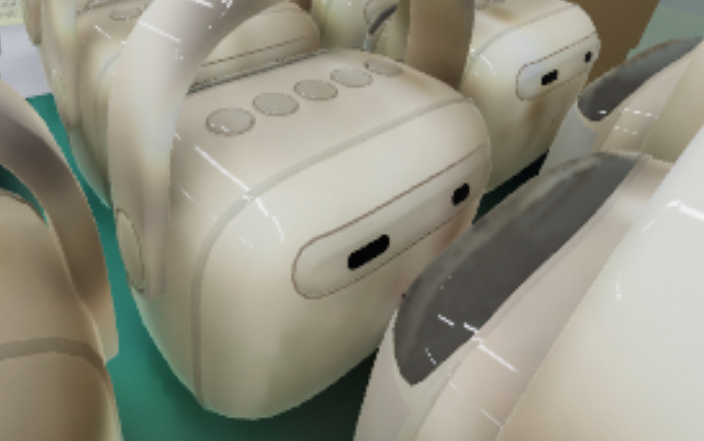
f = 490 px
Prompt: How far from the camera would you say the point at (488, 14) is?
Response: 8 inches

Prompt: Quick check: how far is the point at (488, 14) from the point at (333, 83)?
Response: 4 inches

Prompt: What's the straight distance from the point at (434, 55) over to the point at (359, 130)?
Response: 2 inches

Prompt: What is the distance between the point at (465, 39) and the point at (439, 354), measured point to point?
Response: 4 inches

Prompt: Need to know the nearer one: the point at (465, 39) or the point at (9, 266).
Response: the point at (9, 266)

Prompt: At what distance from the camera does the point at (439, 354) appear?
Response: 3 inches

